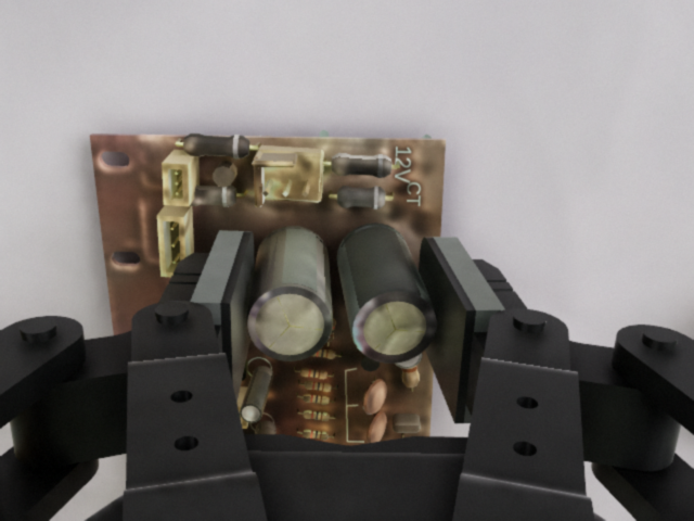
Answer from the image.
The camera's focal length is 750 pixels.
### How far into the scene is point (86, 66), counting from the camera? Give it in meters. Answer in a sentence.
Along the camera's viewing axis, point (86, 66) is 0.160 metres out.

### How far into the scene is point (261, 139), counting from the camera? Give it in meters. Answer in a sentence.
Along the camera's viewing axis, point (261, 139) is 0.161 metres out.

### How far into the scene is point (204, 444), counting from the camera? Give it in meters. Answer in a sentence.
Along the camera's viewing axis, point (204, 444) is 0.078 metres out.

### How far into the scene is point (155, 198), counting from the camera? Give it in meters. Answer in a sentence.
Along the camera's viewing axis, point (155, 198) is 0.167 metres out.

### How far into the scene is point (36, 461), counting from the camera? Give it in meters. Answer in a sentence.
Along the camera's viewing axis, point (36, 461) is 0.110 metres out.

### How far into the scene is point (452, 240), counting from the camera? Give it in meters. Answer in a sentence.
Along the camera's viewing axis, point (452, 240) is 0.152 metres out.

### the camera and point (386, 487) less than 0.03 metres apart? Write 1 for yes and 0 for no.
0

